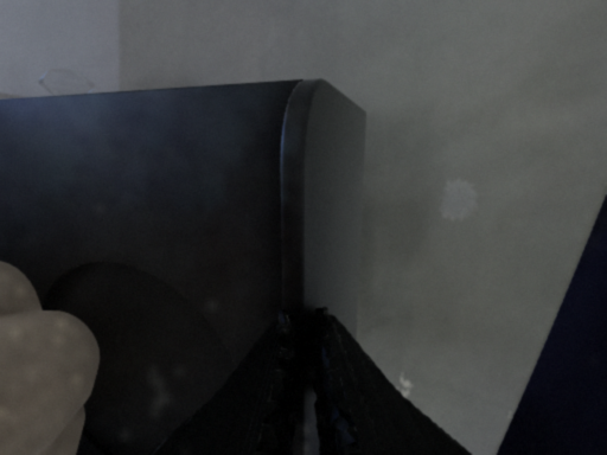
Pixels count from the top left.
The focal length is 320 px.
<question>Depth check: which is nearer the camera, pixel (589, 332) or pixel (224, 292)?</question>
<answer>Pixel (224, 292).</answer>
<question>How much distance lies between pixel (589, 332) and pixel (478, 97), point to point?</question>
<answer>36.7 centimeters.</answer>
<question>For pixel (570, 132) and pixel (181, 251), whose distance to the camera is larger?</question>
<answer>Pixel (570, 132).</answer>
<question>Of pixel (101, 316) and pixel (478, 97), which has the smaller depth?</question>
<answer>Pixel (101, 316).</answer>
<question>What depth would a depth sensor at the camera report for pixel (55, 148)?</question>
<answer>9.2 centimeters.</answer>
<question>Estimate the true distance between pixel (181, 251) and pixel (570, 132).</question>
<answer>19.3 centimeters.</answer>
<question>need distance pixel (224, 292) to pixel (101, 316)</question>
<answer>5.1 centimeters.</answer>
